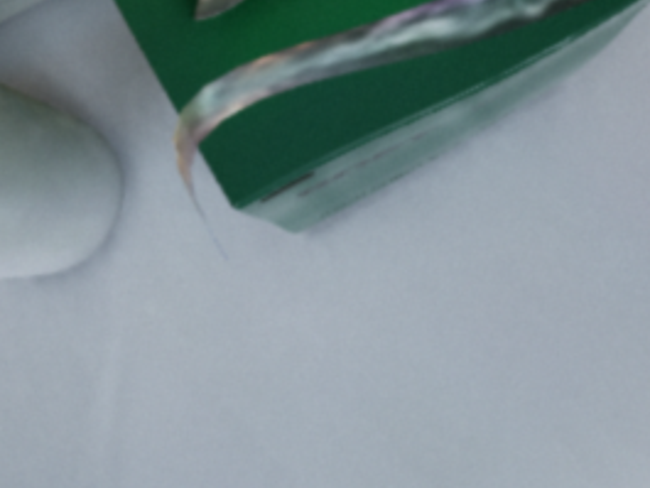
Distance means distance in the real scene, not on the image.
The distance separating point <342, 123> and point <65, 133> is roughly 111mm.
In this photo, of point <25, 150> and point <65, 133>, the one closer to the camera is point <25, 150>.
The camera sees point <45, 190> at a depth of 187mm.
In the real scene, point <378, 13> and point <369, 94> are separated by 16mm, point to point.
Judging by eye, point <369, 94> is 133mm from the camera.
